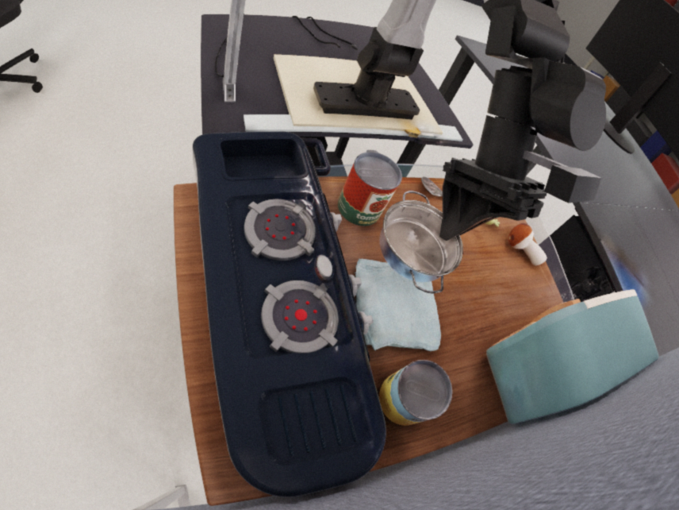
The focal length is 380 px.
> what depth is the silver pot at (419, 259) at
435 millimetres
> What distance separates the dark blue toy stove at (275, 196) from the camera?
463 millimetres
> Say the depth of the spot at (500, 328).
509 millimetres
